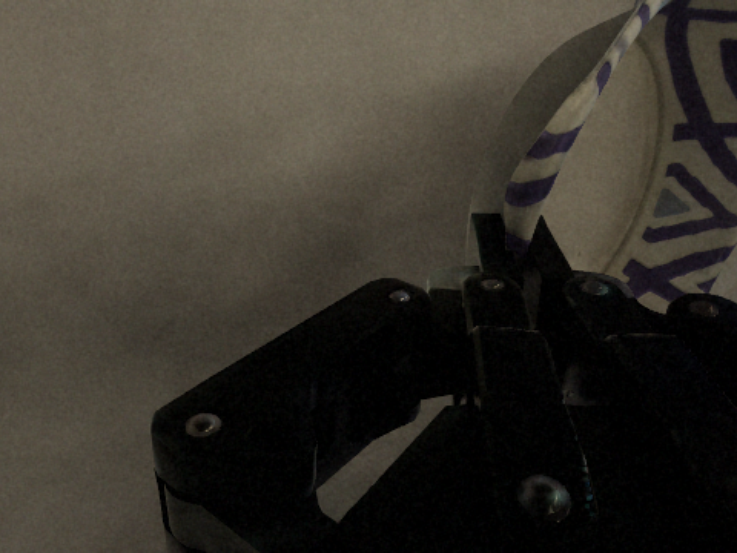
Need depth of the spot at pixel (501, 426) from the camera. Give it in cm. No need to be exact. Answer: Around 8 centimetres
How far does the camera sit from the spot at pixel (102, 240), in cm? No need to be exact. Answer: Around 20 centimetres
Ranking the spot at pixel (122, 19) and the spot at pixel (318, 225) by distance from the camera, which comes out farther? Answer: The spot at pixel (318, 225)
